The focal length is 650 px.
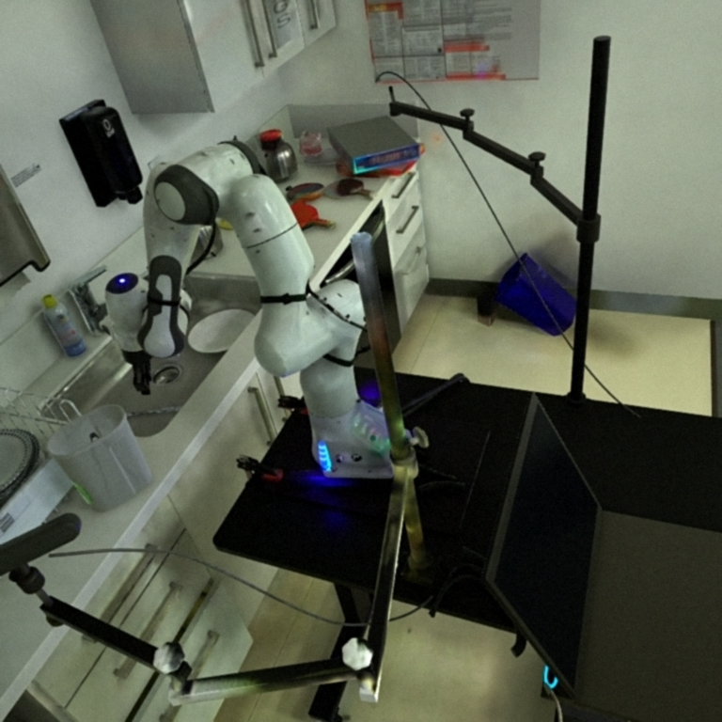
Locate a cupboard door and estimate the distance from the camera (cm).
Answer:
(230, 56), 203.9 cm

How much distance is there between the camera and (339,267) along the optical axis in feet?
7.551

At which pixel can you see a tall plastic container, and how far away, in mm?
(119,471), 1407 mm

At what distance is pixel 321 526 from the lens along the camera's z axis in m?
1.344

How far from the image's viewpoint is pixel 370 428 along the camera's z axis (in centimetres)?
135.4

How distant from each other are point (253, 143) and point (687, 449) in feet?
6.991

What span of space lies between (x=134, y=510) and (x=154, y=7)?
1.403 m

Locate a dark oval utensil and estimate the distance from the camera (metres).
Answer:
[357, 187], 2.513 metres

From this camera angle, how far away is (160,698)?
156.3 cm

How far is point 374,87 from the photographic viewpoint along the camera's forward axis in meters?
2.794

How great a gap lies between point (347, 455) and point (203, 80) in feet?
4.169

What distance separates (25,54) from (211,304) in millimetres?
910

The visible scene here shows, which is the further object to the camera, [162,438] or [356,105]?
[356,105]

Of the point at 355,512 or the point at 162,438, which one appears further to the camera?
the point at 162,438

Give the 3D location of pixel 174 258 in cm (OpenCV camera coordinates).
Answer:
(-36.6, -20.0, 127.2)

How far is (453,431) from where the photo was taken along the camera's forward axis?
4.860 feet

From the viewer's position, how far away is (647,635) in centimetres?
105.5

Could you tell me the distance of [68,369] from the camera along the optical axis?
189.1 centimetres

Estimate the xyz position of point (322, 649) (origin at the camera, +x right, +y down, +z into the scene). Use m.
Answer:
(-0.118, 0.892, 2.008)

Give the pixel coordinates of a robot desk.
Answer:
(407, 547)

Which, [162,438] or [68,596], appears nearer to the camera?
[68,596]
